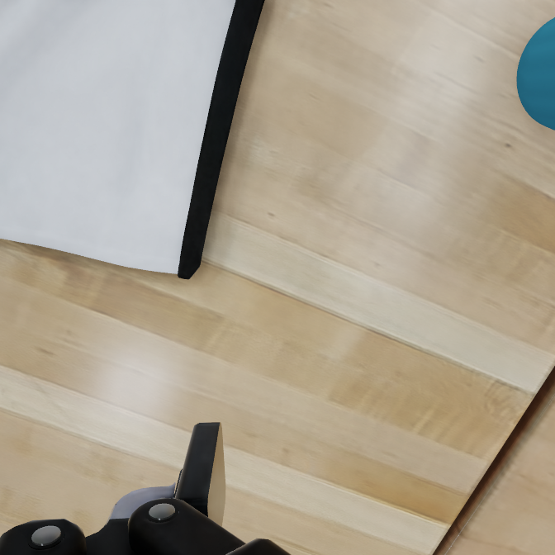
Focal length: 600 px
What translation, sideways and vertical only, points the jaws at pixel <462, 249>? I need it in centimetres. Just the number. Positive means right and down.
(+7.5, -2.3)
Which way and how far, horizontally and vertically, to line the fingers up with pixel <30, 115>? I need it in centimetres. Just the number. Count right and down as positive.
(-14.9, -9.2)
how far till the fingertips are even with pixel <30, 115>
I need it in centimetres. Just the number.
16.3
How far forward along the approach axis does pixel <462, 249> sit relative to the gripper's fingertips? I need it in centimetres. Just the number.
17.8
